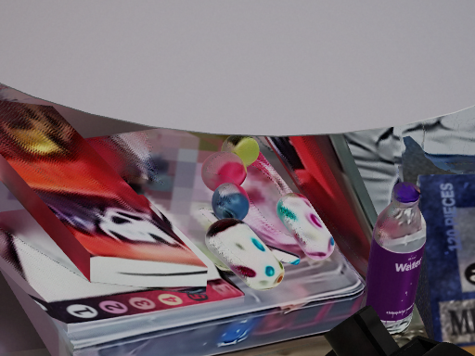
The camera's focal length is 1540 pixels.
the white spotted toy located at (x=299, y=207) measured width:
0.04 m.
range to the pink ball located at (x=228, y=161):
1.90 m.
